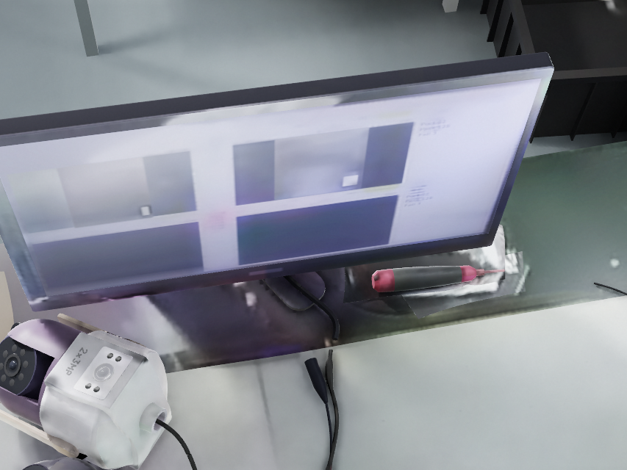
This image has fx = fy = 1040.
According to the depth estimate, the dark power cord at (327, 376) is one hundred twenty-three centimetres from the camera.
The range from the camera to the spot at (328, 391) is one hundred twenty-three centimetres.
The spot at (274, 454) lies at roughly one hundred nineteen centimetres from the camera.
